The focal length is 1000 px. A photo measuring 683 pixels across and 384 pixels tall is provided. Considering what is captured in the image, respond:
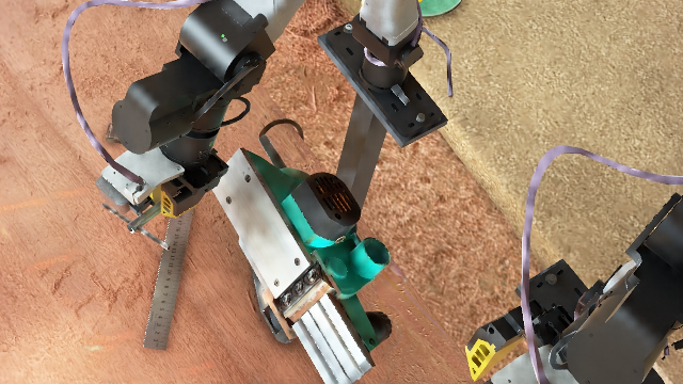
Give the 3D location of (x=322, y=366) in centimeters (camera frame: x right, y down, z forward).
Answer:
(-2.1, 19.9, 114.6)

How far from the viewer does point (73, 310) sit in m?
1.19

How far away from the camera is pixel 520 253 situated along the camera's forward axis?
2.13 meters

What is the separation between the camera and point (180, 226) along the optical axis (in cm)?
126.6

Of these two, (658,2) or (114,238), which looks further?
(658,2)

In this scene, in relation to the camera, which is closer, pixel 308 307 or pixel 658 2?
pixel 308 307

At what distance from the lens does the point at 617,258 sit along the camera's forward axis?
204.2cm

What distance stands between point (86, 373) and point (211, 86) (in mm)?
388

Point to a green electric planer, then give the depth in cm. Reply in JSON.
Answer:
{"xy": [307, 258], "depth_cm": 114.4}

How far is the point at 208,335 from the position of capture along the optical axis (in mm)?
1205

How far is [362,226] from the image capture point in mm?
1305

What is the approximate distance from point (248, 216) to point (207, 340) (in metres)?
0.16

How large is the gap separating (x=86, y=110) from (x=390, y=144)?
0.99m

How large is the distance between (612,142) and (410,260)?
507 millimetres

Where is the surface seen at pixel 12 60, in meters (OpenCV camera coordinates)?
(-0.445, -0.178, 1.358)

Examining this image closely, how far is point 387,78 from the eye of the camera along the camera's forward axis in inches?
54.04

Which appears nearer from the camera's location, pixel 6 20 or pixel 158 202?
pixel 158 202

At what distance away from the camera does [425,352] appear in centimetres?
123.0
